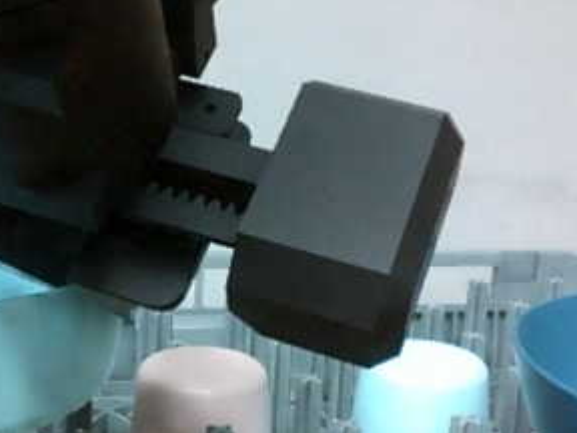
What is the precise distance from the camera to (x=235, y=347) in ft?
2.08

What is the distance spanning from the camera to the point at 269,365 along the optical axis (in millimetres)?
535

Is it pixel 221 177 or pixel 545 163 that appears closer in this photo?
pixel 221 177

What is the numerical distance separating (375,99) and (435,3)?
582 mm

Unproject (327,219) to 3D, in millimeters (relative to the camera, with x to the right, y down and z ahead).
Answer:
(8, 1, 223)

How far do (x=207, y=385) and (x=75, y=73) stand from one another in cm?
26.3

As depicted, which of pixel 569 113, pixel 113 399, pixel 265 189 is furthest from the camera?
pixel 569 113

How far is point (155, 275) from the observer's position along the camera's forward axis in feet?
0.83

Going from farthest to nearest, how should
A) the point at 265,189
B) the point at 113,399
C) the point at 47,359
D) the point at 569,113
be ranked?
the point at 569,113, the point at 113,399, the point at 47,359, the point at 265,189

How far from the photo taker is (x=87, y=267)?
254mm

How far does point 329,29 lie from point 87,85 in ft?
1.95

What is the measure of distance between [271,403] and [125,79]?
1.123ft

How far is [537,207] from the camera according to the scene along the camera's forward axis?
0.86 metres

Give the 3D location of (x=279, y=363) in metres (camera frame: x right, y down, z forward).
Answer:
(-0.005, 0.075, 0.530)

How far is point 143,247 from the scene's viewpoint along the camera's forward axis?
0.844 feet

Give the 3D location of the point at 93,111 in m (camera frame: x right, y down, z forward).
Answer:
(-0.040, -0.022, 0.211)

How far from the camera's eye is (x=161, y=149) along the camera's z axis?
0.24 meters

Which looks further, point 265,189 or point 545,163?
point 545,163

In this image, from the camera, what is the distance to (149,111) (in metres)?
0.23

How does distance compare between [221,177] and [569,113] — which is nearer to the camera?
[221,177]

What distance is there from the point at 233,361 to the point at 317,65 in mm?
369

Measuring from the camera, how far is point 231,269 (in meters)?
0.22

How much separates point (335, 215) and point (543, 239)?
67.5 centimetres
